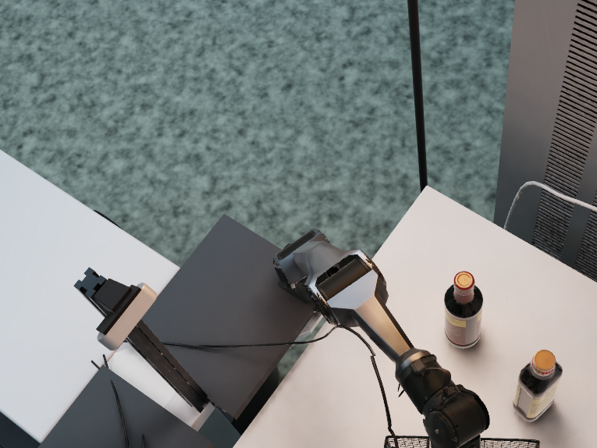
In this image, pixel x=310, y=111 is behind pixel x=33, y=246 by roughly 0.95 meters.
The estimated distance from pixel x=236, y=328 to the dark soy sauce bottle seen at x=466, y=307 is 0.43 meters.
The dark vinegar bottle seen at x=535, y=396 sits 1.43 meters from the camera.
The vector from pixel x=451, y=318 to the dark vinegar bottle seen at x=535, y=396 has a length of 0.19 meters.
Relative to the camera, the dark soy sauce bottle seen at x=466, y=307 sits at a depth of 1.49 meters.
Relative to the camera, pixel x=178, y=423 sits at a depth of 1.62 meters.
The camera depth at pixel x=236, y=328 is 1.68 meters.
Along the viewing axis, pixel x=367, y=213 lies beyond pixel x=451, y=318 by 1.10 meters.
